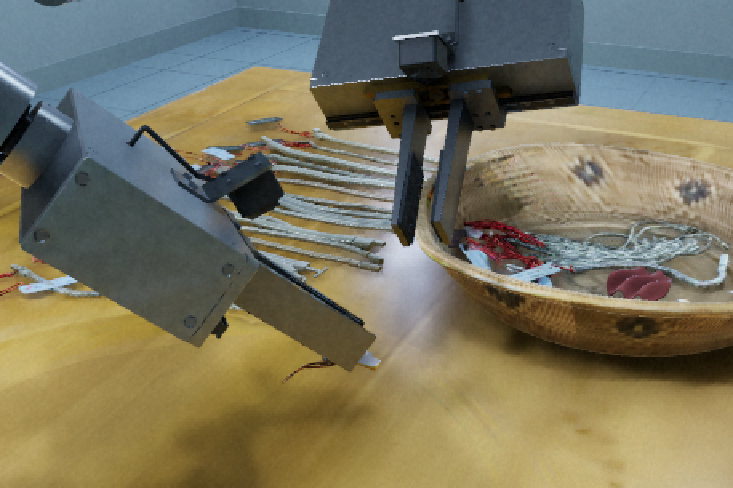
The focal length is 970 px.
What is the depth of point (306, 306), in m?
0.49
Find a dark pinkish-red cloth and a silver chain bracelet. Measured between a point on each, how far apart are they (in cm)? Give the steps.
Dark pinkish-red cloth: at (653, 290), depth ≈ 65.7 cm
Silver chain bracelet: at (722, 269), depth ≈ 68.2 cm
Difference across the image ≈ 5.6 cm
Depth difference = 68.2 - 65.7 = 2.5 cm
Straight-line distance = √(difference across the image² + depth difference²) = √(5.6² + 2.5²) = 6.1 cm
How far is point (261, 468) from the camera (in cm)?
49.4
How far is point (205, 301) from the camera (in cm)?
39.8
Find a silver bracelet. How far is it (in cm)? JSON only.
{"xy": [266, 140], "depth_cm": 95.3}
